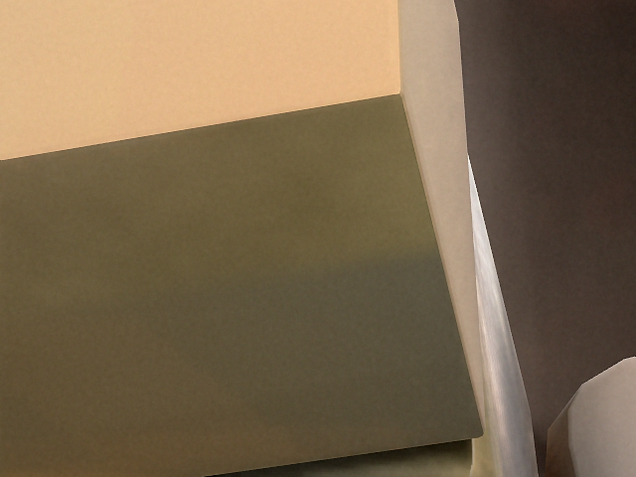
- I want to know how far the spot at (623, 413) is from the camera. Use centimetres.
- 112.1 cm
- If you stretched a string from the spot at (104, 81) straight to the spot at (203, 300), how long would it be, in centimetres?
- 11.2 cm
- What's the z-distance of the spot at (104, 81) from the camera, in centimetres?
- 103.1 cm
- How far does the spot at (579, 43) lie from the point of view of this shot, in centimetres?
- 184.5 cm
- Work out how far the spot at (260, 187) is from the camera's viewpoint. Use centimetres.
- 101.8 cm
